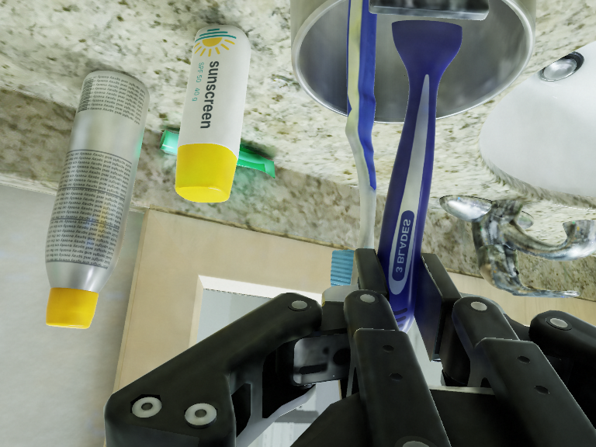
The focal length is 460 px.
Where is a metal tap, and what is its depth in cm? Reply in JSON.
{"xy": [501, 226], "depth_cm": 56.9}
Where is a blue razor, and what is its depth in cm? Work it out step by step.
Location: (400, 221)
Endpoints: (408, 330), (427, 20)
Apparent span = √((427 - 408)² + (330 - 20)²) = 311 px
Real span ≈ 10.3 cm
Depth = focal length · real span / apparent span = 460 · 10.3 / 311 = 15.2 cm
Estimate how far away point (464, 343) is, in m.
0.112
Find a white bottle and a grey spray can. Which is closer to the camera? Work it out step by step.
White bottle: pixel (216, 91), depth ≈ 28.6 cm
Grey spray can: pixel (102, 145), depth ≈ 34.3 cm
Compare the depths: 28.6 < 34.3
Closer: white bottle
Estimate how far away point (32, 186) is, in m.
0.400
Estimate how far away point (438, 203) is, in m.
0.599
